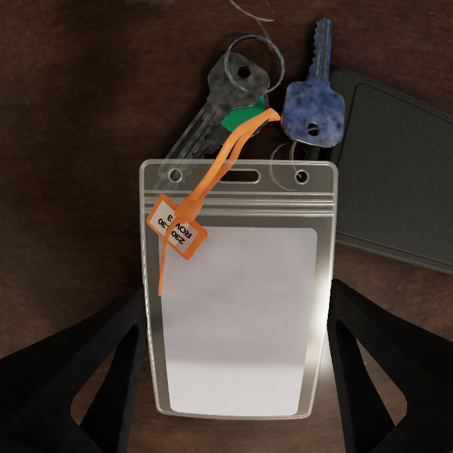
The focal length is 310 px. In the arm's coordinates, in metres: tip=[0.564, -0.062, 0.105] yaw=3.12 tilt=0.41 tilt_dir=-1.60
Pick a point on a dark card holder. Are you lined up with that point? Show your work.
Dark card holder: at (417, 174)
Spot straight below the gripper: (236, 291)
Error right in the image ≈ 0.072 m
Error up in the image ≈ 0.046 m
Image right, in the arm's axes = (cos(yaw), sin(yaw)) = (cos(3.12), sin(3.12)) = (-1.000, 0.022)
Image up, in the arm's axes = (-sin(yaw), cos(yaw)) = (-0.022, -1.000)
Move = error right * image right + error up * image up = 0.072 * (-1.000, 0.022) + 0.046 * (-0.022, -1.000) = (-0.073, -0.044) m
New position = tip + move = (0.564, -0.062) + (-0.073, -0.044) = (0.491, -0.106) m
Length of the move = sqrt((-0.073)^2 + (-0.044)^2) = 0.085 m
Lined up (within 0.02 m)? 0.085 >= 0.02, so no
